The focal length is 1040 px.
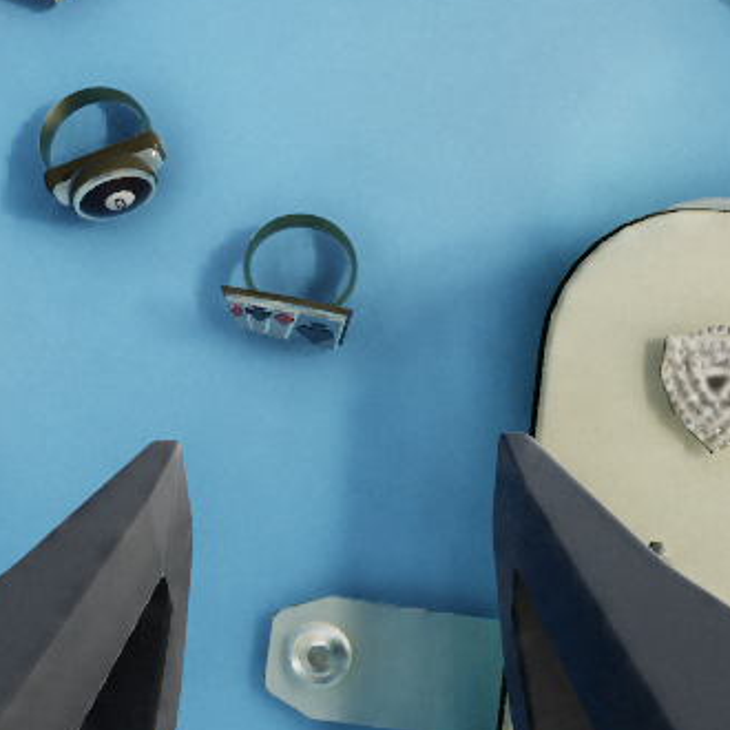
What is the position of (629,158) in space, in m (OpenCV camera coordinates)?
(0.046, -0.036, 0.183)

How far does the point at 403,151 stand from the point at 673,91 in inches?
1.88

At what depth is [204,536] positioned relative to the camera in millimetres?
182

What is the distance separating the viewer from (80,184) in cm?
16.8

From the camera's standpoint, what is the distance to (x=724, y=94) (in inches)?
7.20

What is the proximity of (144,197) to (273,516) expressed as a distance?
59 mm

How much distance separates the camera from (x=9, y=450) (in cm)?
18.2

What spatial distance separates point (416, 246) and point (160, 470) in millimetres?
93

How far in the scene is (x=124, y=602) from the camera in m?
0.09

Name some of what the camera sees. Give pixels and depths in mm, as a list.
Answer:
- silver earring [722, 374]: 155 mm
- ring [313, 317]: 168 mm

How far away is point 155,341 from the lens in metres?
0.18

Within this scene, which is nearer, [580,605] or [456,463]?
[580,605]

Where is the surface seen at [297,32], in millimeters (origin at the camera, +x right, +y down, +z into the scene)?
(-12, -58, 182)

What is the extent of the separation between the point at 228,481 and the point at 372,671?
0.04 m

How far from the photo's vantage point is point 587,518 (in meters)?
0.09

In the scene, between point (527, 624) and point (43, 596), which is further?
point (527, 624)

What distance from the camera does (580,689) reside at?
0.08 meters
